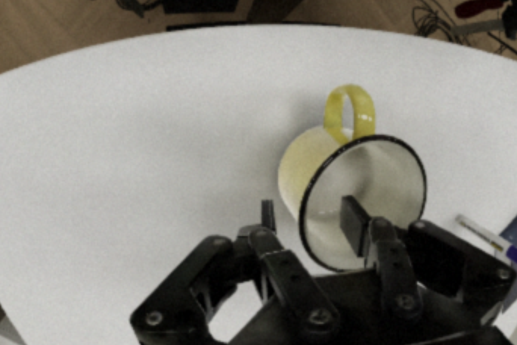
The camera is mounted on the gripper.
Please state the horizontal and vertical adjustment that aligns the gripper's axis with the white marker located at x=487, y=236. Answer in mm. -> 236 mm right, 68 mm down
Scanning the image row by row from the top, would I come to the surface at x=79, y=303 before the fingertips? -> no
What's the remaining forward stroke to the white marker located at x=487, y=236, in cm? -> approximately 5.1 cm
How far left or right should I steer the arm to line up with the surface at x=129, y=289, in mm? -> 167 mm left
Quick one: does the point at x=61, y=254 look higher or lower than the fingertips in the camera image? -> lower
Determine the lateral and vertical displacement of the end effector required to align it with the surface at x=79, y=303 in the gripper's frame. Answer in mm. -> 240 mm left, 153 mm down
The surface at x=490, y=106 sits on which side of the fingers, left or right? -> right
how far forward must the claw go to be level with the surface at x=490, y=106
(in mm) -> approximately 119 mm
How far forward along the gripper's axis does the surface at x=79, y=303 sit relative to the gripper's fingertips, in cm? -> approximately 4.4 cm
